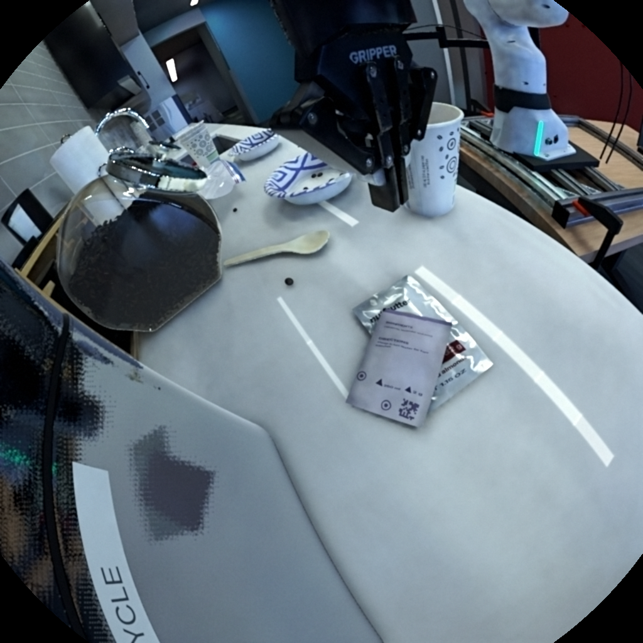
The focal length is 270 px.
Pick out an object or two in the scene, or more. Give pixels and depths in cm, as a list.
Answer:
- patterned paper bowl (251, 154): 53.8 cm
- packets (457, 355): 18.2 cm

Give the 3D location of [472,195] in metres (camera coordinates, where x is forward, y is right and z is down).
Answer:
(0.276, 0.186, -0.155)

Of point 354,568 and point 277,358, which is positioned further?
point 277,358

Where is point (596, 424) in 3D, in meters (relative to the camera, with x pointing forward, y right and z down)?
(0.117, 0.203, 0.076)

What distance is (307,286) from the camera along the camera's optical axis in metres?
0.273

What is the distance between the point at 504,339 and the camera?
0.181m

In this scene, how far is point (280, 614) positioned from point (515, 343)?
225 millimetres

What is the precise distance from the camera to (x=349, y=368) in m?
0.212

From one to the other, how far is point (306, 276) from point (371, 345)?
11.2 centimetres

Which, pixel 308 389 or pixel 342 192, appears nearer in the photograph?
pixel 308 389

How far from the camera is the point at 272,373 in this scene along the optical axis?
0.756 feet

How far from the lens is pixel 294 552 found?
108 millimetres

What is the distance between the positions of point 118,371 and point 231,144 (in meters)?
1.184

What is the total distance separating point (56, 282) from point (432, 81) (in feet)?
1.375

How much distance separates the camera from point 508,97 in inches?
11.89

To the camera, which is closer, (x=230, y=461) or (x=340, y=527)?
(x=230, y=461)

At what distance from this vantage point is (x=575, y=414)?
0.129 meters

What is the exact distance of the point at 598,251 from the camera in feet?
0.887
